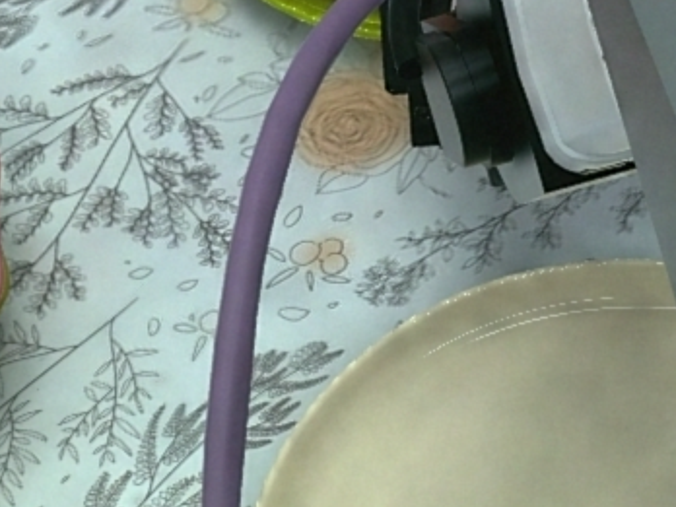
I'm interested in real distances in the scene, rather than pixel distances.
Query: Checking: how far is the spot at pixel (537, 160) from the spot at pixel (305, 418)?
Result: Roughly 0.227 m.
Query: Is the spot at pixel (587, 136) nearer the camera than the spot at pixel (346, 432), or is it the reverse?
Result: The spot at pixel (587, 136).
Query: What's the depth of the spot at pixel (397, 393) in this frame?
Result: Roughly 1.163 m.
Query: How far is the spot at pixel (587, 136) to the spot at pixel (397, 393)?
Result: Roughly 0.265 m.
Query: From the camera, how far is the spot at pixel (305, 418)?
Result: Roughly 1.148 m.
